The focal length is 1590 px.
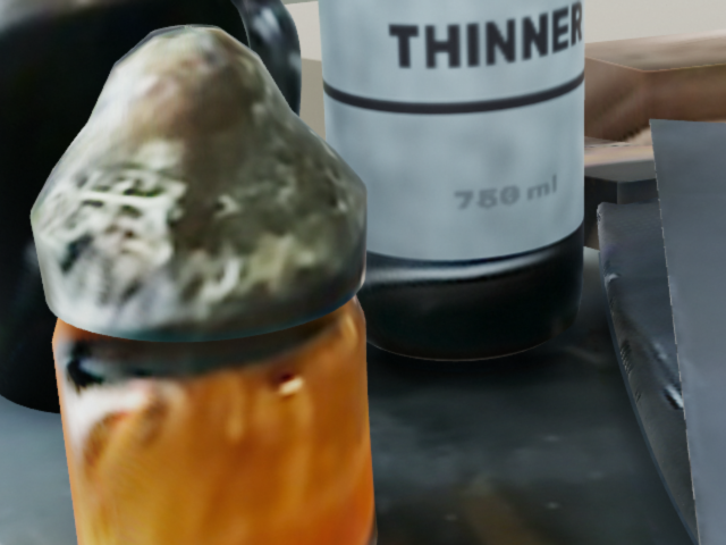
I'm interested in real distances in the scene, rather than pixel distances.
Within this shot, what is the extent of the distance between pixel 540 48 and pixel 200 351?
0.135 meters

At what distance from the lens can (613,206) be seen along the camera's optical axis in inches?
17.17

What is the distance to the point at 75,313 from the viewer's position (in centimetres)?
25.6

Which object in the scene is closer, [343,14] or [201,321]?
[201,321]

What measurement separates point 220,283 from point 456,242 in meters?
0.125

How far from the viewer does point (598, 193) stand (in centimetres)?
44.1

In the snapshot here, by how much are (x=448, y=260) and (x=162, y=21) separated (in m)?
0.087

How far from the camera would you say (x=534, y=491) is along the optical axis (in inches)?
12.65

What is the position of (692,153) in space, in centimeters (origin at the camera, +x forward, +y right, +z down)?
(39.2, 8.1, -2.9)

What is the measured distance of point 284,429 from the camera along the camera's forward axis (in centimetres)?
26.1

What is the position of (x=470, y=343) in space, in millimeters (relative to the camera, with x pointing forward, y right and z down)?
(375, 25, 17)

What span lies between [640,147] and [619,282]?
0.286 feet

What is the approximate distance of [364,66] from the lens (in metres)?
0.358

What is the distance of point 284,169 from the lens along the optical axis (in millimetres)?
255

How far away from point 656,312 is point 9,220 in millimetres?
149

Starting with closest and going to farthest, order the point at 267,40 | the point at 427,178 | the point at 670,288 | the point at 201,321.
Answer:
the point at 201,321 → the point at 267,40 → the point at 670,288 → the point at 427,178

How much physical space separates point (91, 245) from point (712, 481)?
0.115 m

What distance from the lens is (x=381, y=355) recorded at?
0.386 meters

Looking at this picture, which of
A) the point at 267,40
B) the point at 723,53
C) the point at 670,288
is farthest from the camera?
the point at 723,53

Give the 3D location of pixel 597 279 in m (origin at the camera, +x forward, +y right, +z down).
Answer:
(0.426, 0.063, 0.002)

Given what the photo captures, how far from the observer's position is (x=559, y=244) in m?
0.376

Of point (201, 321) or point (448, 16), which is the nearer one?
point (201, 321)
